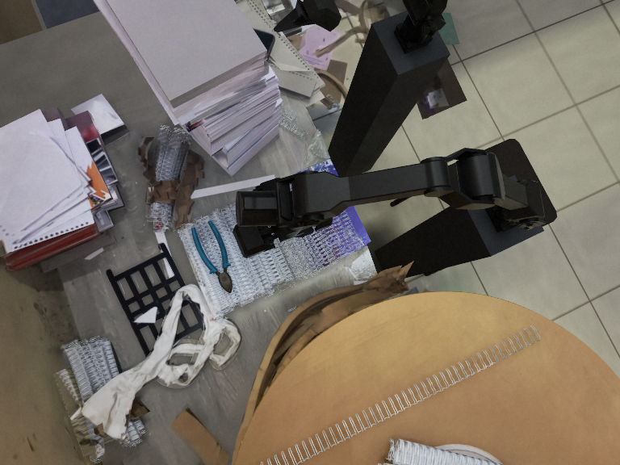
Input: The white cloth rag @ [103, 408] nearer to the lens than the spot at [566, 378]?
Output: No.
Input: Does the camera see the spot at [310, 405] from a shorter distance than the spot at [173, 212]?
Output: Yes.
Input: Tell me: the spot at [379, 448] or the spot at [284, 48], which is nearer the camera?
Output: The spot at [379, 448].
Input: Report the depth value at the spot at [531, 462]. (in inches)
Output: About 20.5 inches.
